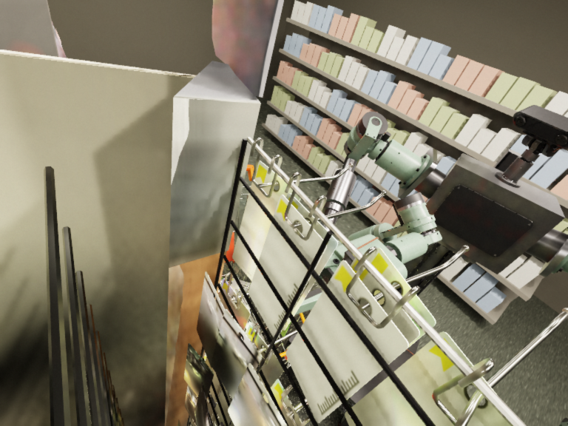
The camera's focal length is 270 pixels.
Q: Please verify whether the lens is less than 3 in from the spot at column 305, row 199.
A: No
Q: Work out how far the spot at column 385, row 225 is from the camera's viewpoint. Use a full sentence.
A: In camera coordinates, the spot at column 385, row 225 has a depth of 24.9 in.
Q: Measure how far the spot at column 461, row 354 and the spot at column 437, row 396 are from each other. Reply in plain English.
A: Straight-line distance, the spot at column 461, row 354 to the spot at column 437, row 396: 1.0 in.
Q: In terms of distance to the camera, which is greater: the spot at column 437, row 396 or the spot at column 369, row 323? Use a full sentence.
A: As for the spot at column 437, row 396 and the spot at column 369, row 323, the farther away is the spot at column 369, row 323.
